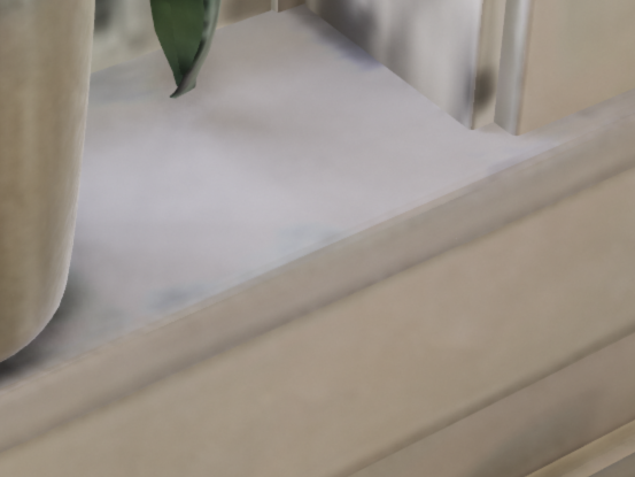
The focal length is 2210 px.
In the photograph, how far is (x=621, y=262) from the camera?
66.2cm

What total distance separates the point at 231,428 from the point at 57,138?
0.132m

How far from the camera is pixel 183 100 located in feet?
1.991

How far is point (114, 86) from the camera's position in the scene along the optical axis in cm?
61.1

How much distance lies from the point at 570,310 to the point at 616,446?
10.2 cm

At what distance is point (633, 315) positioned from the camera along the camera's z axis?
681mm

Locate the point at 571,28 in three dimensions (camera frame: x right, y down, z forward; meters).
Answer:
(0.068, -0.056, 0.589)

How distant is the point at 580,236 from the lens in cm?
64.1

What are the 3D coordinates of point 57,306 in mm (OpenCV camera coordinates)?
(-61, 16, 525)

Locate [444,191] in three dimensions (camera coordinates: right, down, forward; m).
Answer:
(0.033, -0.012, 0.579)

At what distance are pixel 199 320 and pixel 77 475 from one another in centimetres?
5.3

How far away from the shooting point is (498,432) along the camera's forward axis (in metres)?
0.701

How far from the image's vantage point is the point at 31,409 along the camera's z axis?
519 mm

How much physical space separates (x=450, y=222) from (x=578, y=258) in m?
0.076

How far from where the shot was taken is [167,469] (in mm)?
578

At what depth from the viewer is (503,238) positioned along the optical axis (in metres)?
0.618
